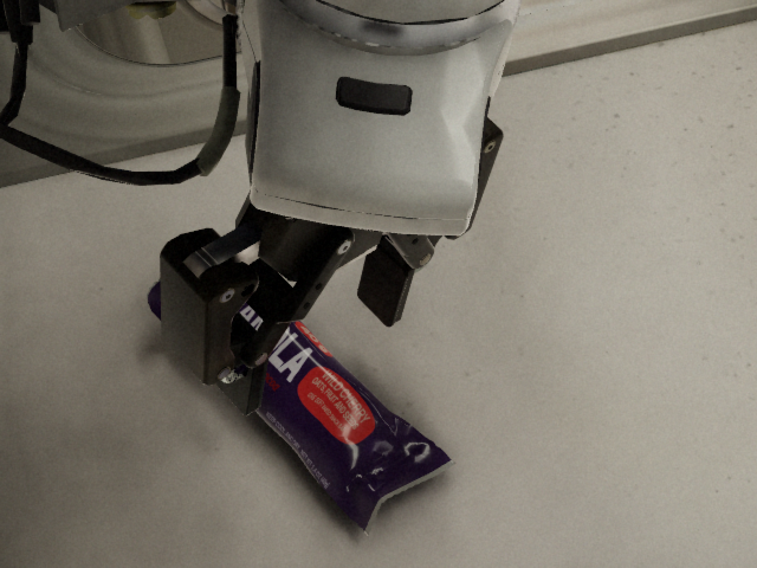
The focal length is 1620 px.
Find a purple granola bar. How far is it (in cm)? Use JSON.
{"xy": [327, 432], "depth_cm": 65.2}
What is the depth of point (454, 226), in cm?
46.7
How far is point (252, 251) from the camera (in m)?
0.56
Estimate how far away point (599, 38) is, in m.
0.79
